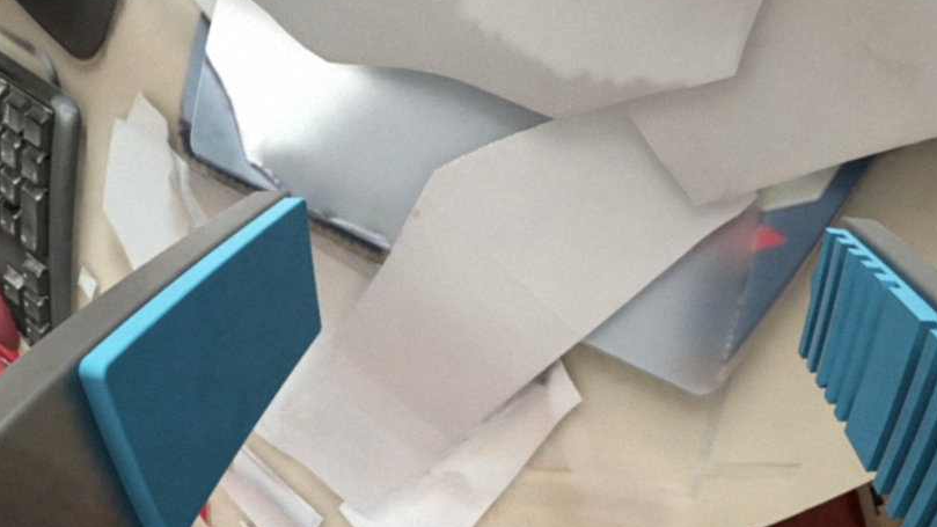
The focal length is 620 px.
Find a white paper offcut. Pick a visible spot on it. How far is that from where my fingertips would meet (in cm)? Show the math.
Where the fingertips would meet: at (563, 274), depth ≈ 8.6 cm
White paper offcut: at (502, 209), depth ≈ 18.1 cm
Forward = object depth - fingertip depth = 18.1 - 8.6 = 9.5 cm
Right of the fingertips ≈ -1.6 cm
Down from the fingertips ≈ -2.6 cm
Straight-line distance = sqrt(forward^2 + right^2 + down^2) = sqrt(9.5^2 + (-1.6)^2 + (-2.6)^2) = 10.0 cm
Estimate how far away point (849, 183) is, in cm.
15.9
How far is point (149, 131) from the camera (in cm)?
19.6
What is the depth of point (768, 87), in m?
0.145
